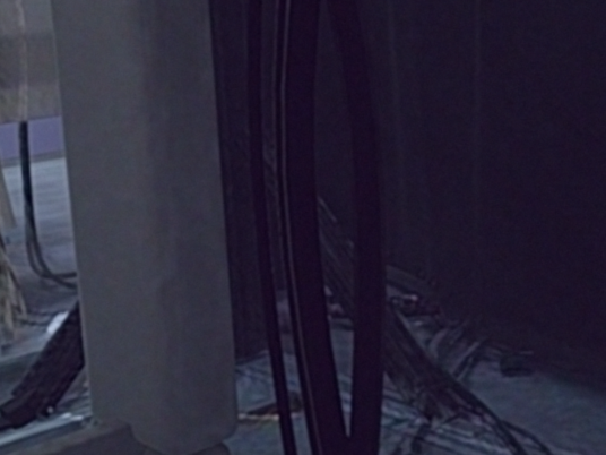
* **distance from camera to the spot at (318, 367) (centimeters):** 43
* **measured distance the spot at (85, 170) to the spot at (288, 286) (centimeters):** 9
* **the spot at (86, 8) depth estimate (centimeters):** 42
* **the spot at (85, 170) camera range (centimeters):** 45
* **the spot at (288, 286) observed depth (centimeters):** 44
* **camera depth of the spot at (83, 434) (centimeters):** 45
